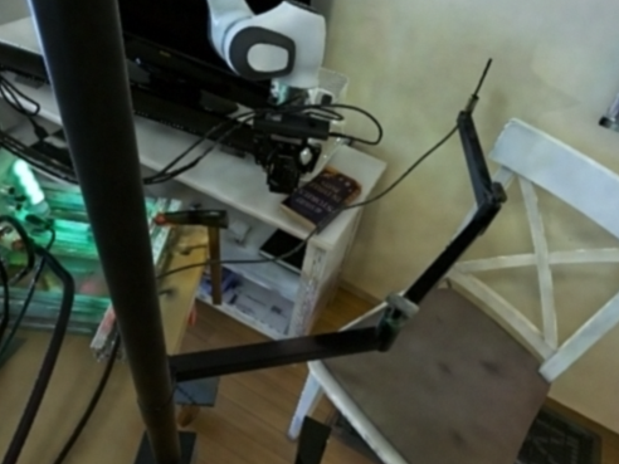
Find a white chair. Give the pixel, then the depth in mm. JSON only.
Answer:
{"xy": [521, 145], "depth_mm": 847}

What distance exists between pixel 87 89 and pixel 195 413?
1.230 metres

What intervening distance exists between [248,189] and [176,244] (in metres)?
0.331

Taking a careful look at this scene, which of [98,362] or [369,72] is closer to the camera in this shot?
[98,362]

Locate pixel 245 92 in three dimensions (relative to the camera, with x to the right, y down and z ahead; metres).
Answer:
(-0.163, -0.369, 1.143)

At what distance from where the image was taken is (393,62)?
3.354 ft

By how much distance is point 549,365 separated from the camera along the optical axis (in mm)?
940

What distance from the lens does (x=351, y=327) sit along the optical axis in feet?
3.266

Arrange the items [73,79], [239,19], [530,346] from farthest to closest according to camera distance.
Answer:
1. [530,346]
2. [239,19]
3. [73,79]

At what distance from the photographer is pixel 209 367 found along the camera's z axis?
42.5 cm

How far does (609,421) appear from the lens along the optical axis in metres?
1.390

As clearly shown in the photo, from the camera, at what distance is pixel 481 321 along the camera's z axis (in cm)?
104.2

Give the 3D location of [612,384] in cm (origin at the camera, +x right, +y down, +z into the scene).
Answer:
(93.7, 46.8, 128.8)

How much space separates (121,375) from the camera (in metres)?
0.575

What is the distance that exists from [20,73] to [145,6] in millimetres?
356

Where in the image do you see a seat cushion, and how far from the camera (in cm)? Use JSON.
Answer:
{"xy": [454, 429], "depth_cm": 85.8}

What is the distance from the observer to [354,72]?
3.578 ft

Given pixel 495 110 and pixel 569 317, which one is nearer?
pixel 495 110

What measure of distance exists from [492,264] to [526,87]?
409mm
